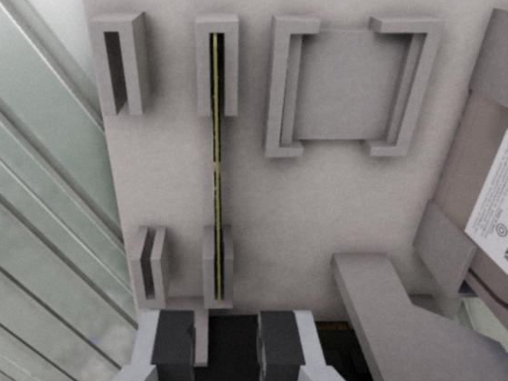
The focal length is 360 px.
need the TCP aimed at the spot at (x=215, y=85), camera frame up or down?
Answer:
up
Is it the ram stick seen at (x=218, y=235) or the spot at (x=503, y=98) that's closer to the gripper fingers?
Answer:
the ram stick seen at (x=218, y=235)
distance left right from fingers to the spot at (x=215, y=85)?
Answer:
3 millimetres to the left
